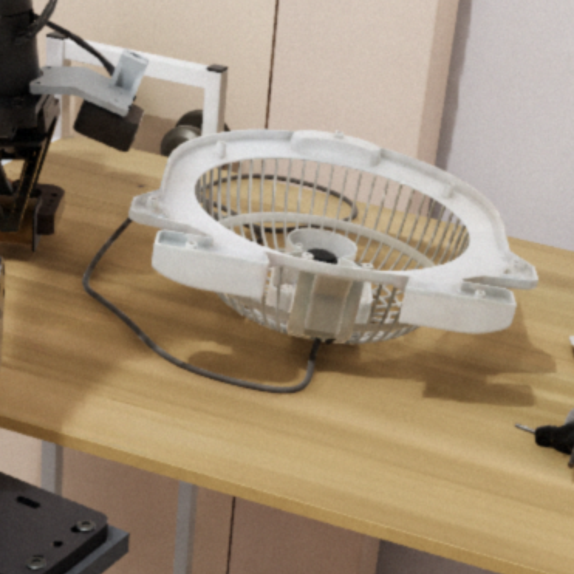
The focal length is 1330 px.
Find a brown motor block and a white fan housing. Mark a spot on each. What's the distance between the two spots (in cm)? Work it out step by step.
Brown motor block: pixel (47, 208), depth ≈ 99.1 cm
White fan housing: pixel (460, 302), depth ≈ 82.4 cm
Gap in the image plane ≈ 30.8 cm
Depth gap = 99.1 - 82.4 = 16.7 cm
Straight-line distance = √(gap in the image plane² + depth gap²) = √(30.8² + 16.7²) = 35.0 cm
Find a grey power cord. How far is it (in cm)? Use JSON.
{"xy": [192, 369], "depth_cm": 86.6}
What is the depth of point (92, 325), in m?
0.913
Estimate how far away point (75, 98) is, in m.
1.338
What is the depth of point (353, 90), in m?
1.244
